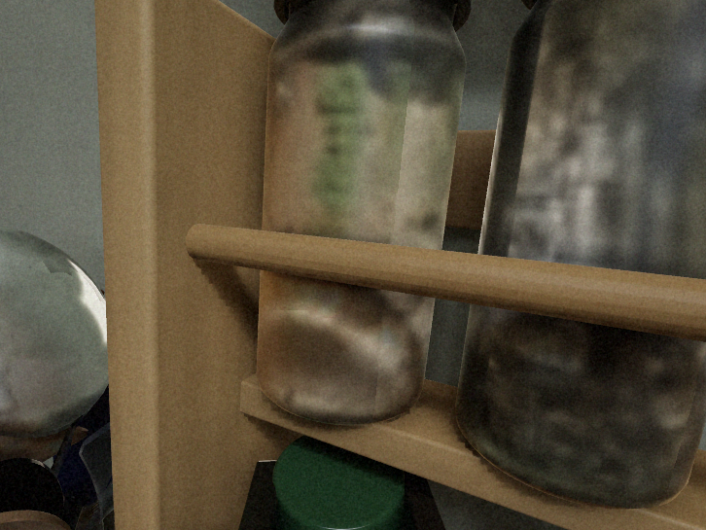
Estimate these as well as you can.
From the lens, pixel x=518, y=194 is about 76 millimeters away.
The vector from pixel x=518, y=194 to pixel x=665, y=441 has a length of 47 millimeters.
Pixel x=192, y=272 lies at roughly 87 millimeters from the camera.
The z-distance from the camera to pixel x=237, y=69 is 93 millimeters.
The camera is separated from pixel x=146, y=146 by 74 millimeters.
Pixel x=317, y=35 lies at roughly 79 millimeters from the camera.
